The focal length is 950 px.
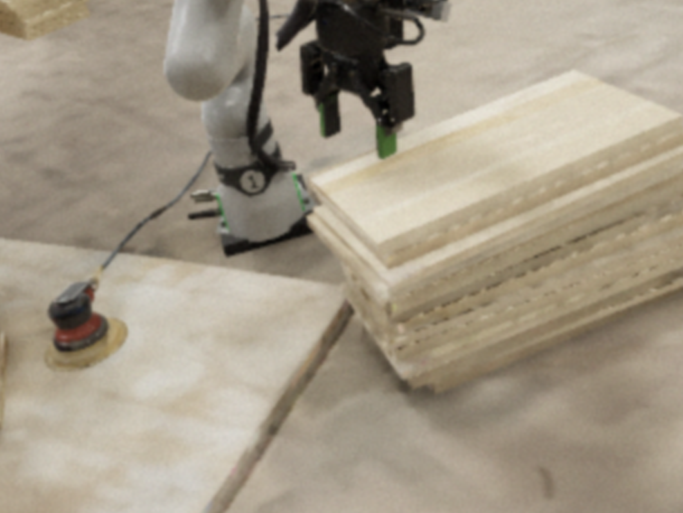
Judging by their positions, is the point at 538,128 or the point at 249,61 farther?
the point at 249,61

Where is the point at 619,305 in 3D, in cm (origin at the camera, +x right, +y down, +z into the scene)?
(37.2, 6.6, 126.6)

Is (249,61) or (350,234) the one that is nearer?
(350,234)

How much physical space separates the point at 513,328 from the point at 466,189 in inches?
7.52

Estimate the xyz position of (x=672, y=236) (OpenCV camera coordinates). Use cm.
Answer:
(43.7, -2.6, 124.8)

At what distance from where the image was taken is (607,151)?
120.3 cm

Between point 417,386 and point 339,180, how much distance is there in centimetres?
30.1

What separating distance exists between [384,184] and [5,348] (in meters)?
0.707

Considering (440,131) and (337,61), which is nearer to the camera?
(337,61)

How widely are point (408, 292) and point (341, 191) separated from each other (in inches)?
7.68

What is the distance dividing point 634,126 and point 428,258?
336 mm

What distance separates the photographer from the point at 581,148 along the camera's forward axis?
1.211 meters

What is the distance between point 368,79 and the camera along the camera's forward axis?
3.203 feet

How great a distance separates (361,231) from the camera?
117.2cm

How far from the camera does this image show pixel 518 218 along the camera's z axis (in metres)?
1.174

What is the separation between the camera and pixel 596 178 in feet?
3.946

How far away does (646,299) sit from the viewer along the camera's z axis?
1275 mm

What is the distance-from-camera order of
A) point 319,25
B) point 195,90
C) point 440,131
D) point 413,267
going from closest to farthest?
point 319,25
point 413,267
point 440,131
point 195,90

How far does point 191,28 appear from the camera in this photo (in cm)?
144.1

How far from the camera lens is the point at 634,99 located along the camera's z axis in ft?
4.252

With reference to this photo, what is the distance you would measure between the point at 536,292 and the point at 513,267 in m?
0.045

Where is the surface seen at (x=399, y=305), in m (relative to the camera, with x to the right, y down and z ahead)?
(0.072, 0.061, 1.175)

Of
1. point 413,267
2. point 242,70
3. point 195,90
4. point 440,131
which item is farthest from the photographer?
point 242,70
